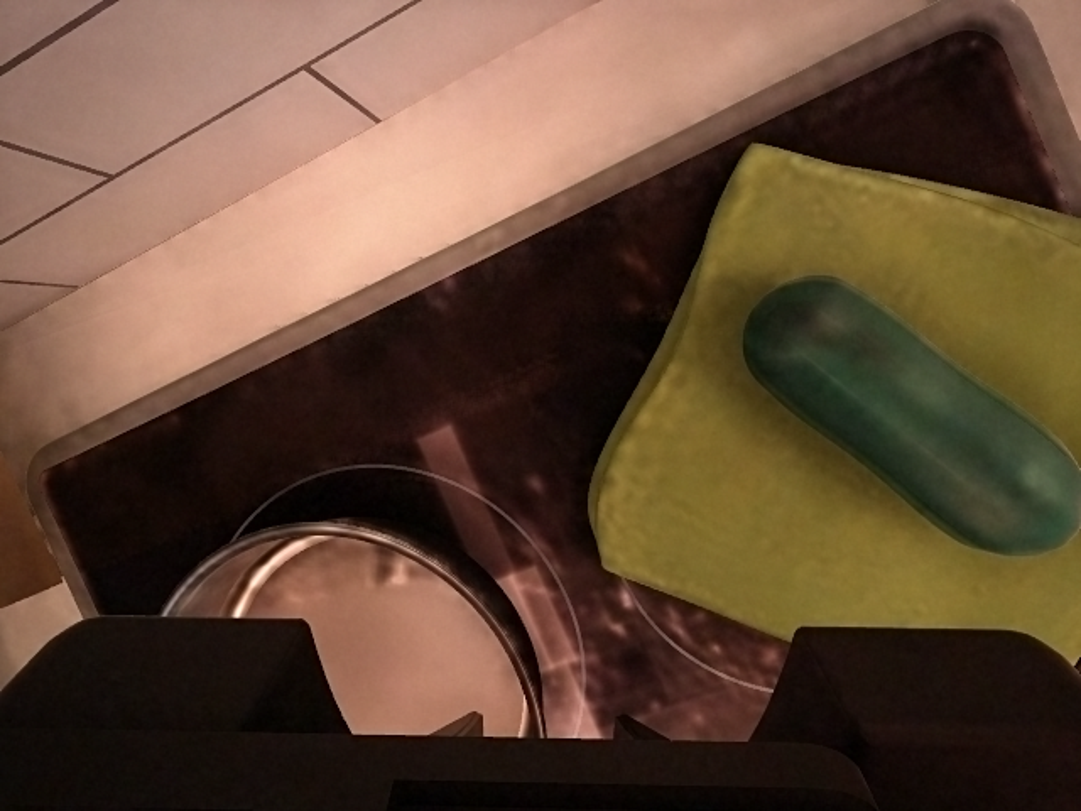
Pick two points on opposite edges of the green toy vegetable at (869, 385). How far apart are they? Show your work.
Physical size ≈ 6.9 cm
Opposite edges: (758, 302), (1072, 537)
Size in pixels = √((1072 - 758)² + (537 - 302)²) = 392 px
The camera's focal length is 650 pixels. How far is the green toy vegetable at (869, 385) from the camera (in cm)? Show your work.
Depth = focal length · physical size / size in pixels = 650 · 6.9 / 392 = 11.4 cm
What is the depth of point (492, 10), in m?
0.140
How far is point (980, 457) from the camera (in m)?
0.115
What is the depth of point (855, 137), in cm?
14.4
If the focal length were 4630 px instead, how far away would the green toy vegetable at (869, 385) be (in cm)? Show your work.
Depth = focal length · physical size / size in pixels = 4630 · 6.9 / 392 = 81.5 cm
